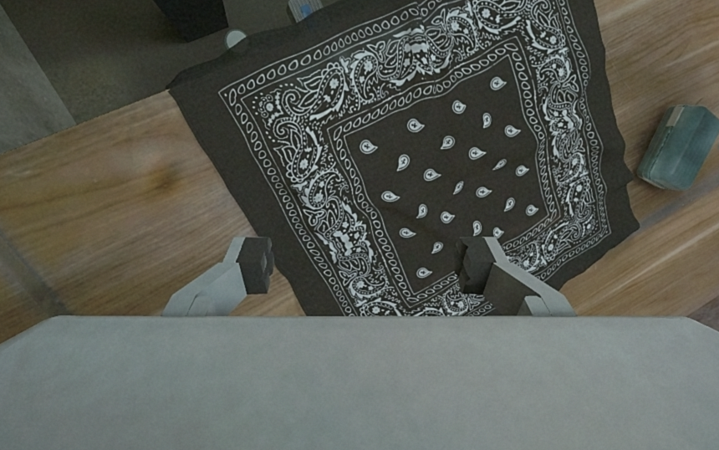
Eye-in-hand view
**Question:** Which one is more distant from the lens: the surface at 214,324 or the teal container @ 667,161?
**Answer:** the teal container @ 667,161

**Question:** Which one is more distant from the lens: the surface at 569,296 or the surface at 696,322?
**Answer:** the surface at 569,296

**Question:** Which one is more distant from the lens: the surface at 701,219 or the surface at 399,423?
**Answer:** the surface at 701,219

